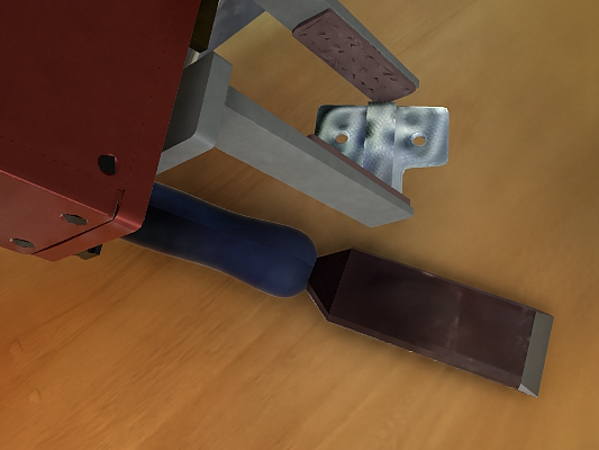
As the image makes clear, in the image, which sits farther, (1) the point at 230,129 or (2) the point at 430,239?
(2) the point at 430,239

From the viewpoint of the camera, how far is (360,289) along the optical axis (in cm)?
26.9

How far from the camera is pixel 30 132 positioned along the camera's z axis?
4.17 inches

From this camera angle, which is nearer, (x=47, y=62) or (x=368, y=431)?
(x=47, y=62)

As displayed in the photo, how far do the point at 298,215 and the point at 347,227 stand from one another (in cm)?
2.7

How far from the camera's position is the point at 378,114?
24.0 centimetres

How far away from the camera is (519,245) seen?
0.924 feet

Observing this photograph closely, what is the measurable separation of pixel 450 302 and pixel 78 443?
18.3 cm

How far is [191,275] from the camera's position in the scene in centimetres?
29.9

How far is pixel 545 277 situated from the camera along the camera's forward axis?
0.898 feet

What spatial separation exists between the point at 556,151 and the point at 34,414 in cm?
29.1

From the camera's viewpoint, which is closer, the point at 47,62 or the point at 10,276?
the point at 47,62

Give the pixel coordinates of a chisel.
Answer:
[380,313]

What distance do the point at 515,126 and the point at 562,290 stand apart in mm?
93

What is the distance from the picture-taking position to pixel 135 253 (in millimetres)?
308

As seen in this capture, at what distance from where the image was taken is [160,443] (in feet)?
0.879

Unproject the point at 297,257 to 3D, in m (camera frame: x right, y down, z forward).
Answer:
(-0.001, 0.014, 0.263)

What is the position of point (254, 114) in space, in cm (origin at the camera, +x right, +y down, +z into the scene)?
(-1.3, -3.1, 16.3)
